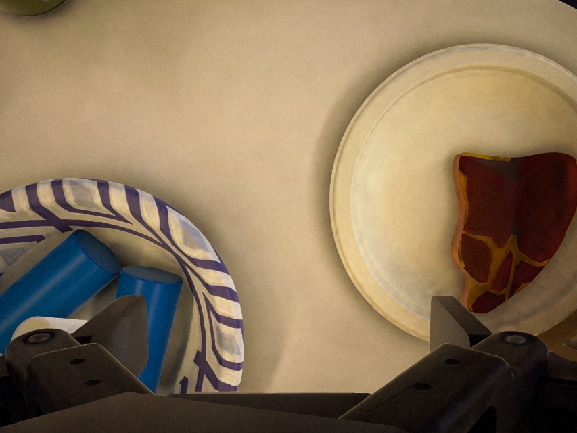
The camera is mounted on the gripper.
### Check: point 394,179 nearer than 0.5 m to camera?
Yes.

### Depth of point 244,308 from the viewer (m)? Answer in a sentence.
Point 244,308 appears at a camera distance of 0.260 m.

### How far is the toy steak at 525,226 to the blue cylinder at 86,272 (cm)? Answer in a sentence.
The actual distance between the toy steak at 525,226 and the blue cylinder at 86,272 is close to 21.4 cm.

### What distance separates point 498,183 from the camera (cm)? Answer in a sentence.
The depth of point 498,183 is 24.5 cm.

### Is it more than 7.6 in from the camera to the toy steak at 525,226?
Yes.

